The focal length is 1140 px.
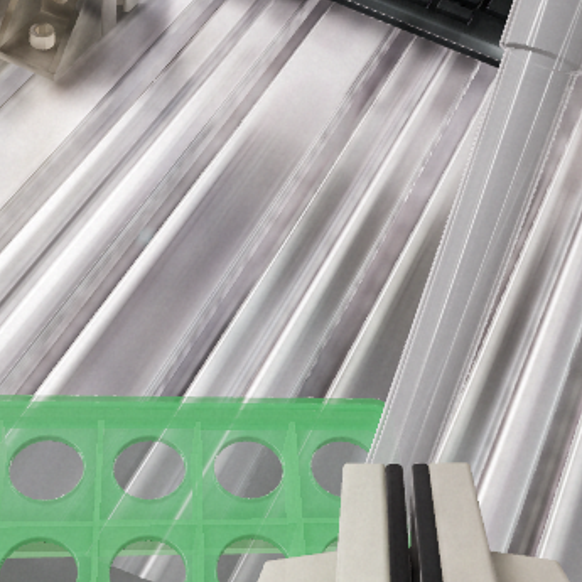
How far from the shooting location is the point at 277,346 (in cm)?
38.3

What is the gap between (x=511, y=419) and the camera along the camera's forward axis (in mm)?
377

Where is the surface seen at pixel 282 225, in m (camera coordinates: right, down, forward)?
(-0.003, -0.025, 0.433)

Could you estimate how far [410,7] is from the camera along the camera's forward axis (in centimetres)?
48.1

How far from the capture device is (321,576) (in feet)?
0.288

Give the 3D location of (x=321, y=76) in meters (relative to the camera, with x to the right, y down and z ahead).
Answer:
(0.013, -0.089, 0.472)

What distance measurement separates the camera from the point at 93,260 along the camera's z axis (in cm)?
39.5

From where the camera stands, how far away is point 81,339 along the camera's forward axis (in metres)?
0.374

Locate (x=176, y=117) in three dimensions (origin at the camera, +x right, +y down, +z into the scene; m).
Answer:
(-0.044, -0.068, 0.445)

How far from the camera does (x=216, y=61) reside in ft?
1.552

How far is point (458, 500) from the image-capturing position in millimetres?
92

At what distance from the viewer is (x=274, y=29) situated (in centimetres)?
48.7
